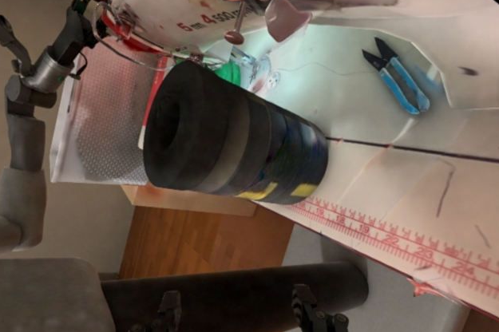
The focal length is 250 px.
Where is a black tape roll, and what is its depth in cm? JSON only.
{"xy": [206, 148], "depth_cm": 19.2}
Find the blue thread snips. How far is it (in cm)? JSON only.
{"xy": [390, 53], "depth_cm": 25.2}
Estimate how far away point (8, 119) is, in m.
0.561
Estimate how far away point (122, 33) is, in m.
0.258
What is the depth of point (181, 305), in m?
0.355
